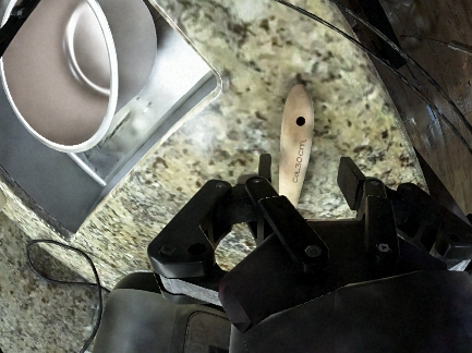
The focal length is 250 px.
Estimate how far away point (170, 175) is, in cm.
20.9
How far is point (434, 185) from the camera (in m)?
0.40
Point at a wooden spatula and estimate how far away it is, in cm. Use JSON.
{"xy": [291, 138], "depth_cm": 16.5}
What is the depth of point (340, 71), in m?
0.16
